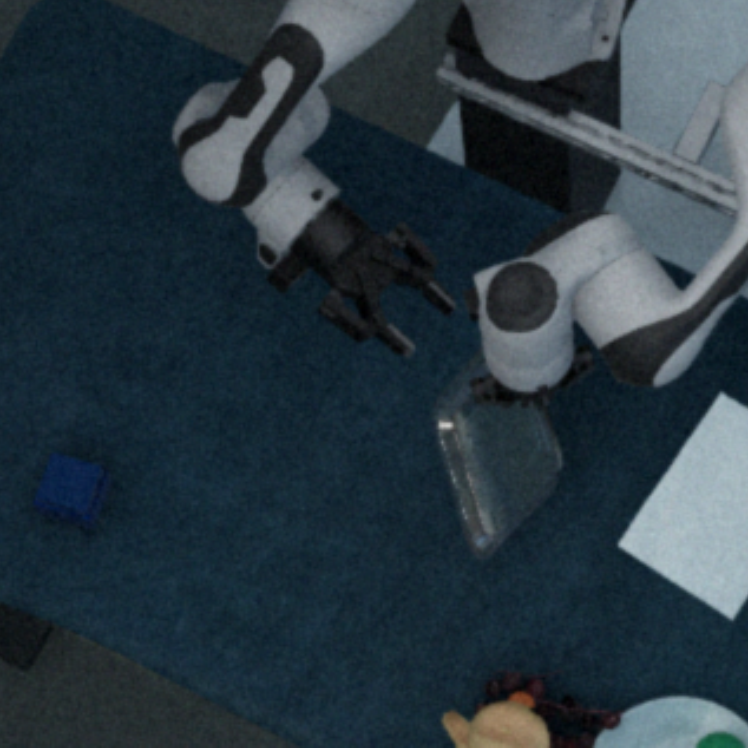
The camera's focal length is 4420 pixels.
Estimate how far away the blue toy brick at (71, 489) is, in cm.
476.5
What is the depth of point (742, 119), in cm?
416.4
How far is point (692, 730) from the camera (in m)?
4.696
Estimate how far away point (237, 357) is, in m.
4.845
